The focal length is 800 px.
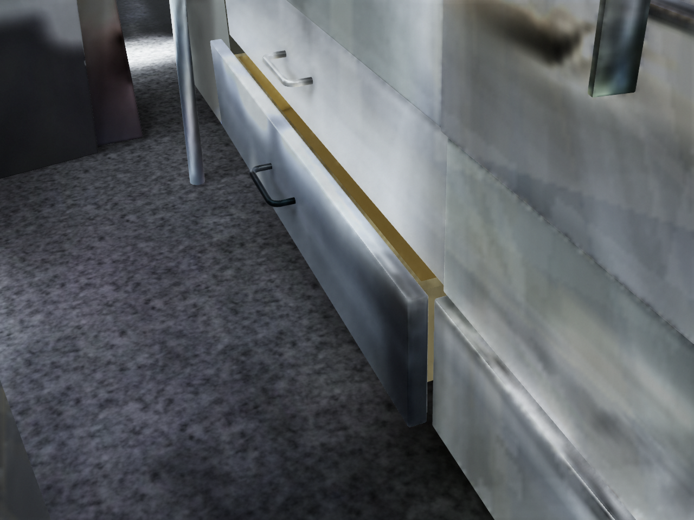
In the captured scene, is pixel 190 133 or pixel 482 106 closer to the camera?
pixel 482 106

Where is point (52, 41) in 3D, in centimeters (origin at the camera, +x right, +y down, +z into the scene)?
(-49.2, -36.5, 133.2)

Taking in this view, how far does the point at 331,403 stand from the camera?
915 mm

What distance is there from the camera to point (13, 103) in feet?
4.511

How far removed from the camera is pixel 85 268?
1.187m

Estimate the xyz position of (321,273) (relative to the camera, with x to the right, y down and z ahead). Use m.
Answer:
(-0.029, 0.015, 0.907)

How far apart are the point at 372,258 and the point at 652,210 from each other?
1.199 ft

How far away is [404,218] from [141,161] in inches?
36.06

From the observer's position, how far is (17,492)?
0.200 meters

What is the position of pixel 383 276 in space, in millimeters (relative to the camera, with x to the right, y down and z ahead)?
(31, 14, 697)

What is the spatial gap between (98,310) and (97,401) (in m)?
0.191

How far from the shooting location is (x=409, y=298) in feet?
2.143

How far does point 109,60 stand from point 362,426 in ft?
3.078

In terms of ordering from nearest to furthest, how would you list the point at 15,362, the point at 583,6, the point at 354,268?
the point at 583,6, the point at 354,268, the point at 15,362

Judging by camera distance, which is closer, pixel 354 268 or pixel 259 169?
pixel 354 268

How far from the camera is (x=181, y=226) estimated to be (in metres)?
1.283

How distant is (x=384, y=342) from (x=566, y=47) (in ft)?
1.272

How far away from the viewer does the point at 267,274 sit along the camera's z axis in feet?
3.773

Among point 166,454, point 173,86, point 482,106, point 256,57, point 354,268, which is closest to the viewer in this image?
point 482,106

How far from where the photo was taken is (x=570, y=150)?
421mm

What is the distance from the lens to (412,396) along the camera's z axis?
0.709 meters

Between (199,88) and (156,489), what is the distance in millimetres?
1168
